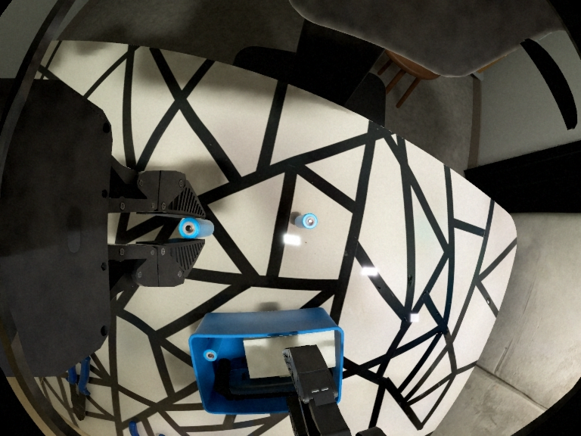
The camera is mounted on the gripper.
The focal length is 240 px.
Farther one, point (220, 239) or the blue battery near (191, 228)? Answer in a sentence. Point (220, 239) is the farther one.
Verify: point (184, 33) has smaller depth from the camera than point (326, 152). Yes or no? no
camera to the blue handled pliers near (83, 384) distance pls
Tell me briefly. About 27.3 centimetres from the camera.
Quick one: depth of point (332, 428)? Answer in a sentence. It's roughly 11.0 centimetres from the lens.
Which of point (231, 245) and point (475, 263) is at the greater distance from the camera? Answer in a sentence. I'd go with point (475, 263).
depth of point (416, 159)
Tell me briefly. Close to 37.9 centimetres.
